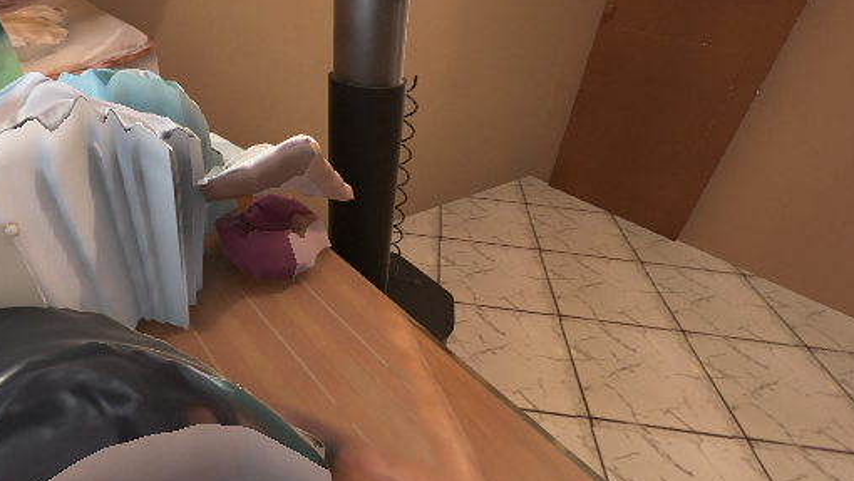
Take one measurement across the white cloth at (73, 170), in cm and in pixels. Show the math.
Actual span: about 10.4 cm
Opposite edges: (35, 280), (98, 100)
Span in the image = sqrt((98 - 35)^2 + (280 - 100)^2) = 191 px
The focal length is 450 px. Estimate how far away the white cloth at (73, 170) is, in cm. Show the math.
Depth = focal length * actual span / span in the image = 450 * 10.4 / 191 = 24.5 cm
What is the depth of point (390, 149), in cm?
91.9
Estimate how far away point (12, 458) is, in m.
0.139
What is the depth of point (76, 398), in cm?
16.1
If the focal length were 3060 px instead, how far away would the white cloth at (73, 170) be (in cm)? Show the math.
Depth = focal length * actual span / span in the image = 3060 * 10.4 / 191 = 166.6 cm
